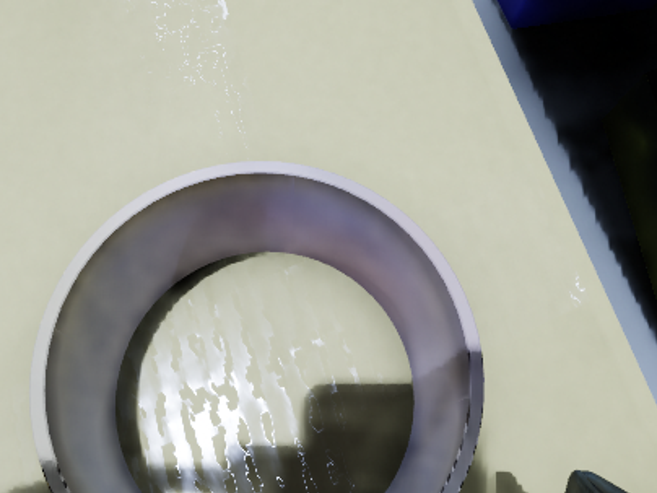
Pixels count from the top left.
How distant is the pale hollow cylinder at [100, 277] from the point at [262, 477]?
0.064 meters

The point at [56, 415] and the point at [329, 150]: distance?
0.106 meters

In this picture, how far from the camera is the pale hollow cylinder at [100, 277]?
0.119 meters

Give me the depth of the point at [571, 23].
1.292 meters

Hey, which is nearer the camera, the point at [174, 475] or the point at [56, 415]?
the point at [56, 415]

